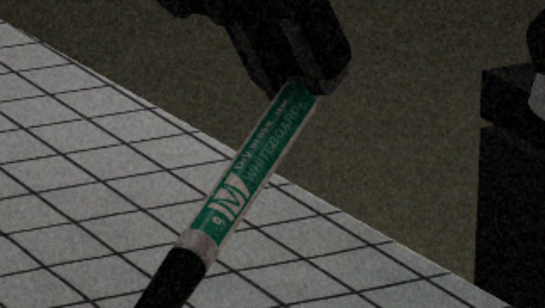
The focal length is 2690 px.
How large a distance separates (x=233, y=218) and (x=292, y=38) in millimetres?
79

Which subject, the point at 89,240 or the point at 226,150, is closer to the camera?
the point at 89,240

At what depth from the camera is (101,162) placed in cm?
143.5

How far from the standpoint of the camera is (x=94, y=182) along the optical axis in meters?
1.405

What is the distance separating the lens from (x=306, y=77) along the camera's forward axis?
1.041m

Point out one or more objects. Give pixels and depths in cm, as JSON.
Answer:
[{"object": "marker", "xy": [233, 181], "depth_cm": 100.8}, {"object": "cylinder", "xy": [177, 268], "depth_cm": 97.7}]

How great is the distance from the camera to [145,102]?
1.531 m

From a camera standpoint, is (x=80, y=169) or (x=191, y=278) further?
(x=80, y=169)

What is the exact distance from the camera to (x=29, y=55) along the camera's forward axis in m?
1.614

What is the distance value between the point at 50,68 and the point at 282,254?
32.4 cm

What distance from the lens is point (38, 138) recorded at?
1.470 meters

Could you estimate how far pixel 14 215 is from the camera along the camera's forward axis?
1.358m

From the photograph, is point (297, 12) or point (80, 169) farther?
point (80, 169)

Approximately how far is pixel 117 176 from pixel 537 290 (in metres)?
0.244

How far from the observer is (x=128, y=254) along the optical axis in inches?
51.53

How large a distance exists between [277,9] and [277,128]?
0.149 ft

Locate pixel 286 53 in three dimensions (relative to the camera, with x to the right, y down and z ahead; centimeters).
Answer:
(0.5, -3.9, 106.0)

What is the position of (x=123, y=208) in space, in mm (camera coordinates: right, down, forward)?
(-76, 28, 1369)
